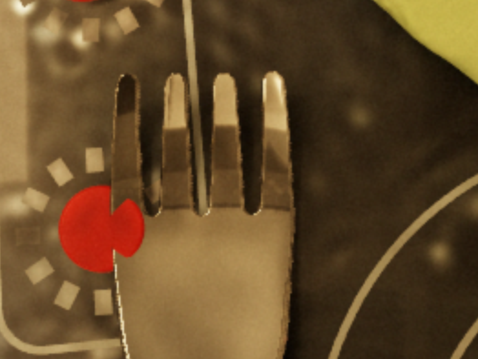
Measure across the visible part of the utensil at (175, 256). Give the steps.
True size ≈ 2.4 cm
Edges: (113, 256), (291, 256)
Size in the image = 291 − 113 = 178 px
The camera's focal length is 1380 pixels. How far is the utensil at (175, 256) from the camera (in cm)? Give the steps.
Distance from the camera = focal length × true size ÷ size in the image = 1380 × 2.4 ÷ 178 = 18.6 cm
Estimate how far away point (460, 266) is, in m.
0.185
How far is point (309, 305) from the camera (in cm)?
18.4
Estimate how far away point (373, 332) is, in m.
0.184
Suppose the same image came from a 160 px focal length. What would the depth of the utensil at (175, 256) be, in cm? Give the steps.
Distance from the camera = focal length × true size ÷ size in the image = 160 × 2.4 ÷ 178 = 2.2 cm
